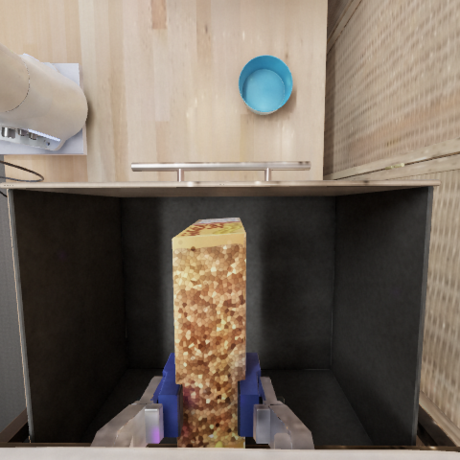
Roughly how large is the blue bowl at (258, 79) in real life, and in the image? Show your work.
Real size ≈ 11.8 cm
Edges: (249, 60), (280, 106)
Size in pixels = √((280 - 249)² + (106 - 60)²) = 55 px
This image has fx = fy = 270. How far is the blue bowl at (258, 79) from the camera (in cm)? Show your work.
Depth = focal length × real size / size in pixels = 270 × 11.8 / 55 = 57.9 cm
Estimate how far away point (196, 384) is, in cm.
12.6
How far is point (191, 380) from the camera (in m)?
0.13
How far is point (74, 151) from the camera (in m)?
0.62
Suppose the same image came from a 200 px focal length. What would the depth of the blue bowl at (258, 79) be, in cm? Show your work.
Depth = focal length × real size / size in pixels = 200 × 11.8 / 55 = 42.9 cm
